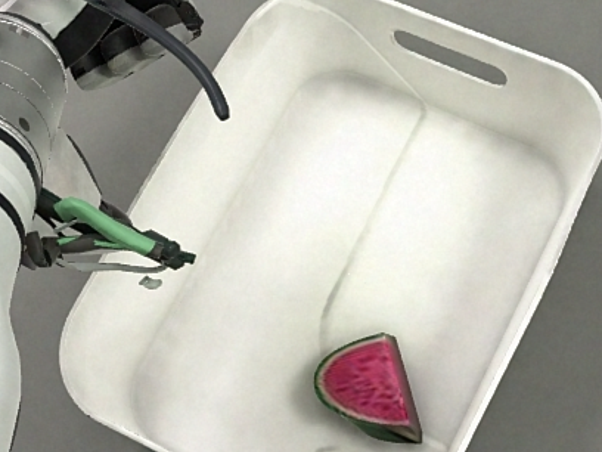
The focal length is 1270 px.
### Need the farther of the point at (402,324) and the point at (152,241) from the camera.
The point at (402,324)

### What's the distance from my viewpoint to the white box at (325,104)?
796mm

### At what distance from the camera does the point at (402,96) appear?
790mm

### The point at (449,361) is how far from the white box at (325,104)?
182mm

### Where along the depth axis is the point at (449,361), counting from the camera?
725mm

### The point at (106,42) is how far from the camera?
570mm

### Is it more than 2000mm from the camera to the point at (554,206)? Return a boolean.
False

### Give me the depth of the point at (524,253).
744mm

